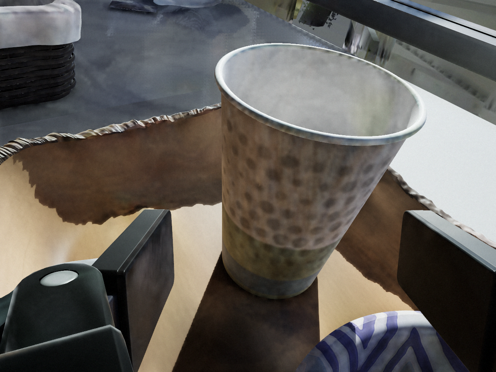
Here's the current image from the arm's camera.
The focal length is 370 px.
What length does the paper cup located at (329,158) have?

0.111 m

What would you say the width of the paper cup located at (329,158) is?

0.072 m

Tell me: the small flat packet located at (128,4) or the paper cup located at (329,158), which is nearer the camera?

The paper cup

